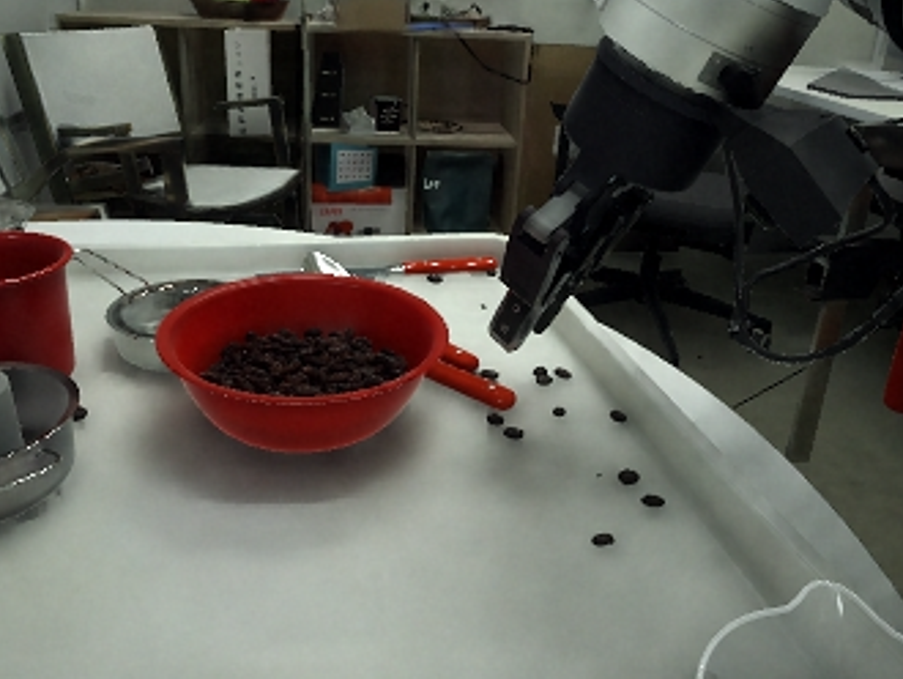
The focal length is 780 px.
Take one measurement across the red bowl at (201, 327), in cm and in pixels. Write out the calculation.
True size ≈ 14.0 cm
Edge pixels: (164, 362), (437, 362)
Size in the image = 437 − 164 = 273 px
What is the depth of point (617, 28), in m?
0.350
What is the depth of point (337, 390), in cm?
44.2
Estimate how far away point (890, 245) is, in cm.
53.6
